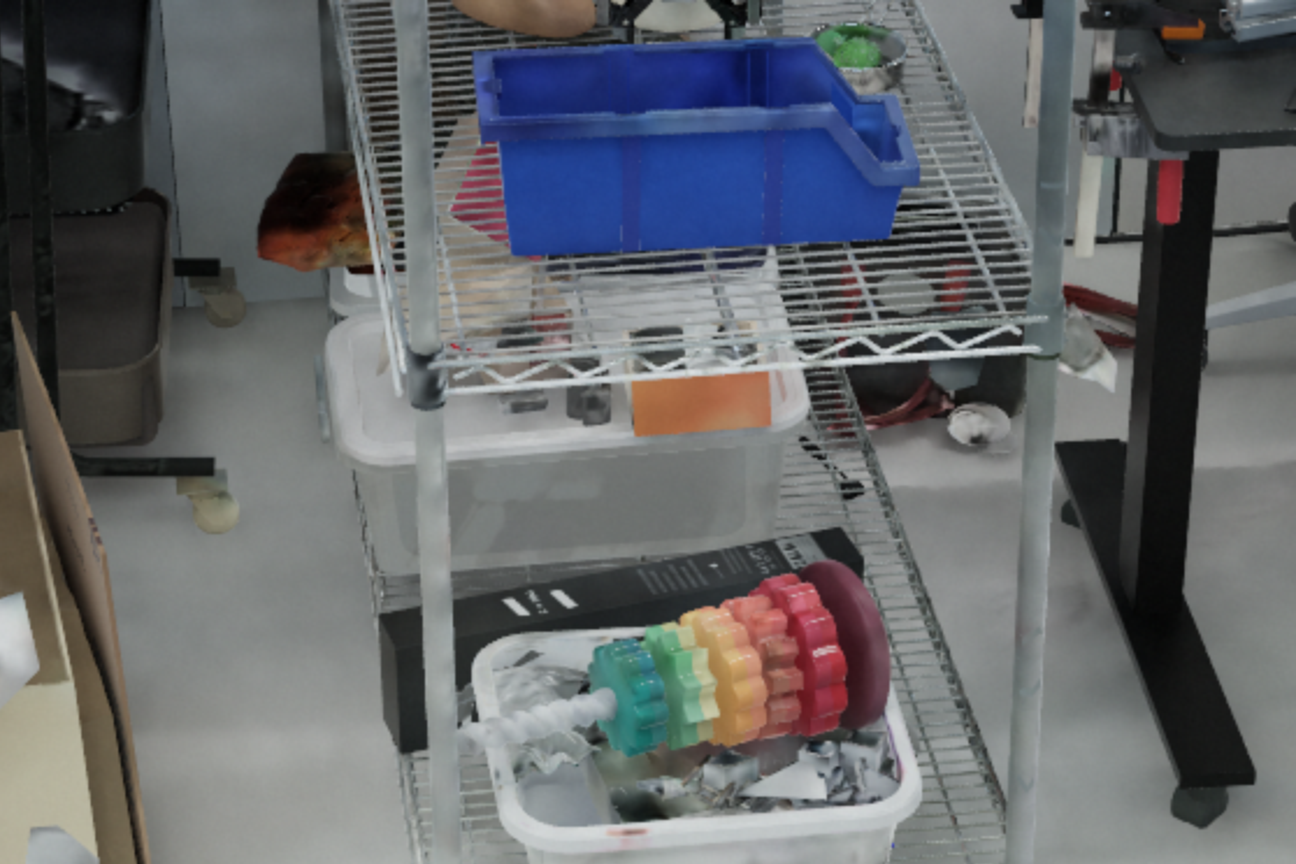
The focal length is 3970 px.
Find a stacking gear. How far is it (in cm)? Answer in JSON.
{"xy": [646, 686], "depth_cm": 340.2}
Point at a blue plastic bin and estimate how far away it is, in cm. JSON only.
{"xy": [688, 138], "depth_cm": 323.2}
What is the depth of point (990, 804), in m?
3.831
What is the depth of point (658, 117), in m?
3.211
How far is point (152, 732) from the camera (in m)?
3.968
